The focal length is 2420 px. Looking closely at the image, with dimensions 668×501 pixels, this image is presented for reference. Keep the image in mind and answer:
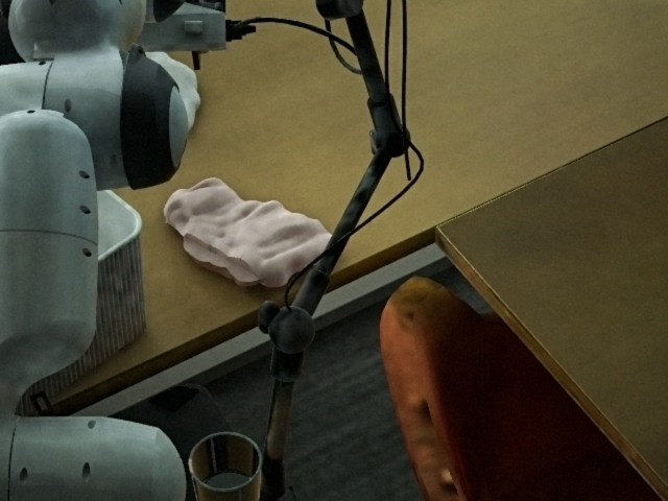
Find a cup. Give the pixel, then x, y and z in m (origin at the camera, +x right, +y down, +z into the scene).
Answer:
[227,455], at (-0.105, 0.202, 2.376)

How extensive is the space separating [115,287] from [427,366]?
331 millimetres

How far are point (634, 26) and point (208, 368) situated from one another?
2.974 feet

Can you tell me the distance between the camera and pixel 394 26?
2.854 meters

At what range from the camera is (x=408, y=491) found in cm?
332.5

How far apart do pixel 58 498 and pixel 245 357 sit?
1.640m

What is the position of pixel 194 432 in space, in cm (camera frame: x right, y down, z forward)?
(-14.0, 18.3, 242.8)

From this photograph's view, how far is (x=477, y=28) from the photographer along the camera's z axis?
284.9 cm

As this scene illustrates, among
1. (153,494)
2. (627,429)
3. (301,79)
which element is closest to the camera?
(153,494)

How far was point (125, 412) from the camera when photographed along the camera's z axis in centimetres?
244.6

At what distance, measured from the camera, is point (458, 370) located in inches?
103.70

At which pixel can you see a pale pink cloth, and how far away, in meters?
(253,249), 2.560 meters

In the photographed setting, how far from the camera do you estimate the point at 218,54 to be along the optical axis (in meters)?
2.826

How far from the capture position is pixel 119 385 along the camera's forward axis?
251.3 cm

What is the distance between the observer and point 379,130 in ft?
7.504

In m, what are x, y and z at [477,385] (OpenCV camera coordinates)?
(0.159, 0.150, 2.682)

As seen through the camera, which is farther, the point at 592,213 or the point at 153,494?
the point at 592,213

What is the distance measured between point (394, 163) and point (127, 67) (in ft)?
2.414

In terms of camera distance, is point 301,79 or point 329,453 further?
point 329,453
